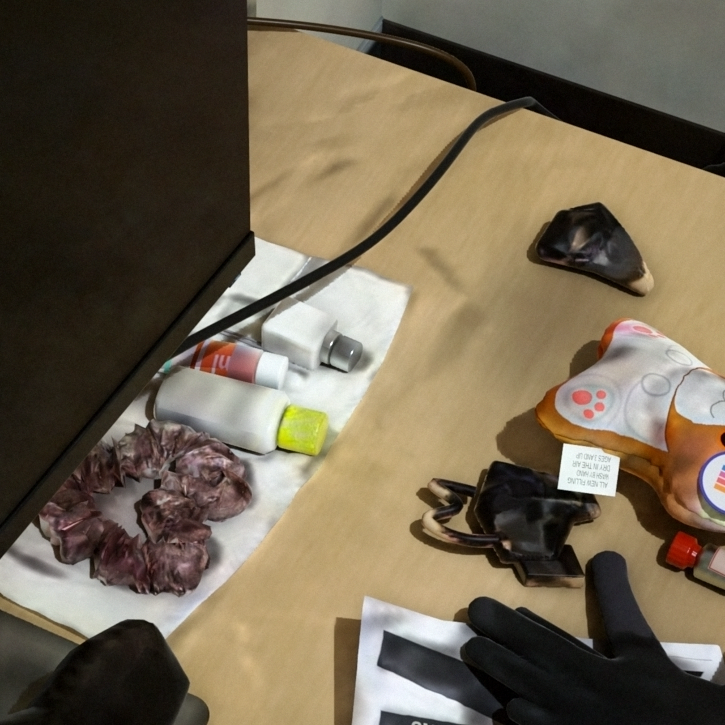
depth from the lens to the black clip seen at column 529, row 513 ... 1.20 metres.
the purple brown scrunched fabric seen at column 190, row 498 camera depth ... 1.20 metres.
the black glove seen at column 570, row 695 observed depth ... 1.11 metres.
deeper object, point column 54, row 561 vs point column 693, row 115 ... Point column 693, row 115.
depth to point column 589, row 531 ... 1.22 metres.
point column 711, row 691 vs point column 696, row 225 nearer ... Point column 711, row 691.
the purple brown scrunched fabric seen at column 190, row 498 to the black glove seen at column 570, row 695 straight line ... 0.22 metres.
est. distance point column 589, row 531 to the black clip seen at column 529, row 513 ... 0.04 metres.
